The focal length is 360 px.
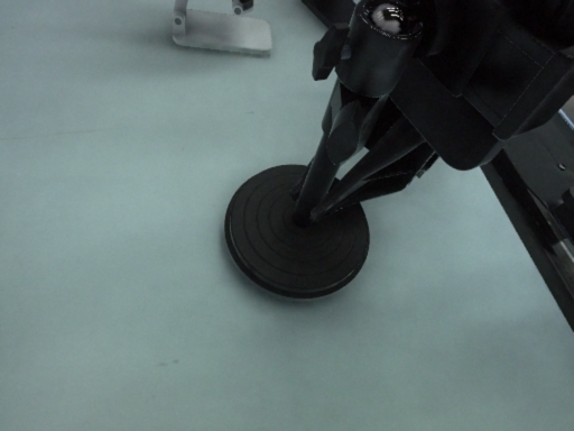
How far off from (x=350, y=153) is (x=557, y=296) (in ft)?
0.978

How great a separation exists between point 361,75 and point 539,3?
0.060 meters

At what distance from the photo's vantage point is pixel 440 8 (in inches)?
5.02

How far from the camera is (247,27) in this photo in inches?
16.78

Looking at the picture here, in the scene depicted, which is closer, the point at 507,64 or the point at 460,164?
the point at 507,64

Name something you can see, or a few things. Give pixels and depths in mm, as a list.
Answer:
- white phone stand (205, 24): 415 mm

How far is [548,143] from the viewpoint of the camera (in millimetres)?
420

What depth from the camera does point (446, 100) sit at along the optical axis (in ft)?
0.541

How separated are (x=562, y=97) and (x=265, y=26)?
38.5 centimetres

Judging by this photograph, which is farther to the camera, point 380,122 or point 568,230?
point 568,230

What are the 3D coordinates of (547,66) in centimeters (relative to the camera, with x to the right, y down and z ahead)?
(7.9, -4.5, 10.9)

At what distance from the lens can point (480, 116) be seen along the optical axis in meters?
0.151

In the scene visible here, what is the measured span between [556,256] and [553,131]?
6.90 inches

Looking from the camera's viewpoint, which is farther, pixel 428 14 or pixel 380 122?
pixel 380 122

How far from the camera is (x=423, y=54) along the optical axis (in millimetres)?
141

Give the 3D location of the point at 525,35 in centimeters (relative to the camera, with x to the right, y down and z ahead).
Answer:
(7.5, -5.7, 11.3)

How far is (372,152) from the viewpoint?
0.718ft

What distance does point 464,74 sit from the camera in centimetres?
13.7
